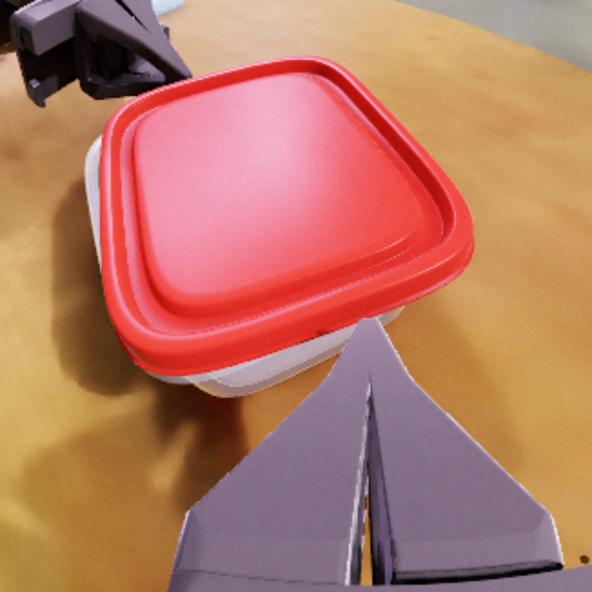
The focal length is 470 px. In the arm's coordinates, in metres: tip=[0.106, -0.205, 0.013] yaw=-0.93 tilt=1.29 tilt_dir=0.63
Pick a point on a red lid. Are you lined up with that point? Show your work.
Red lid: pixel (244, 164)
Going straight down, the gripper lands at: (366, 413)
Gap right in the image ≈ -0.044 m
Gap up in the image ≈ 0.068 m
Image right, in the arm's axes = (cos(yaw), sin(yaw)) = (cos(-0.93), sin(-0.93)) = (0.598, -0.802)
Image up, in the arm's axes = (-sin(yaw), cos(yaw)) = (0.802, 0.598)
Move = gap right × image right + gap up × image up = -0.044 × (0.598, -0.802) + 0.068 × (0.802, 0.598) = (0.028, 0.076) m
Target = tip + move = (0.106, -0.205) + (0.028, 0.076) = (0.134, -0.129) m
Distance to move = √(0.028² + 0.076²) = 0.081 m
Lined up (within 0.02 m)? 0.081 ≥ 0.02, so no
